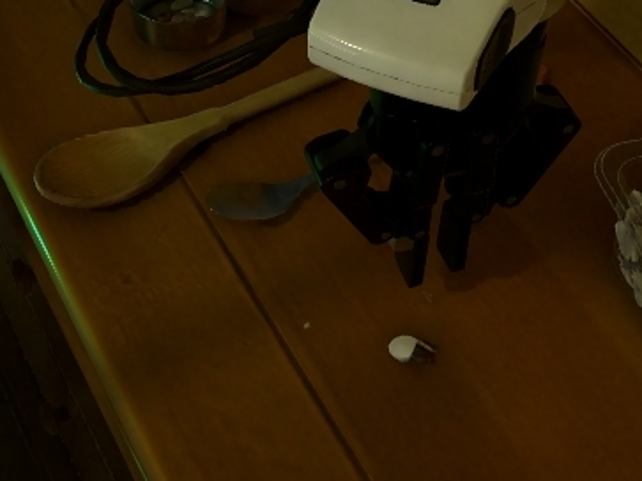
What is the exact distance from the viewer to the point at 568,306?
660mm

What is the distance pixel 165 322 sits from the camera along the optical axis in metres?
0.65

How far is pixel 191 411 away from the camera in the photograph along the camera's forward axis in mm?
610

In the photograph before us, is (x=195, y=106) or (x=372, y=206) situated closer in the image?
(x=372, y=206)

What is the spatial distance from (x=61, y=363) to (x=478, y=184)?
2.575 ft

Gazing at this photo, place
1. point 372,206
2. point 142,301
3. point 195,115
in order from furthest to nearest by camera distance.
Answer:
point 195,115
point 142,301
point 372,206

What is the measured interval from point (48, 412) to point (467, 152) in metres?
0.88

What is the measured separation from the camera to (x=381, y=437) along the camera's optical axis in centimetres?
60.2

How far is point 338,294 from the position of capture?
66.1 centimetres

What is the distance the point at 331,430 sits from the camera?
604mm

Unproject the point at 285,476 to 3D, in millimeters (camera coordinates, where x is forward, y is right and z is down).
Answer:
(587, -16, 110)

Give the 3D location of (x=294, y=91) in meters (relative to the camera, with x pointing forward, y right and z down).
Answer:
(0.755, -0.016, -0.091)

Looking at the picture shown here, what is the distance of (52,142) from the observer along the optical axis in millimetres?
731

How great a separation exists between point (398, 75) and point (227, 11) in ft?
1.32

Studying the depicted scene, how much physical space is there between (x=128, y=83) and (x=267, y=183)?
0.22 meters

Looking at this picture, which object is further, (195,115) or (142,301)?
(195,115)

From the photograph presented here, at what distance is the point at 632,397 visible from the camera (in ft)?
2.04
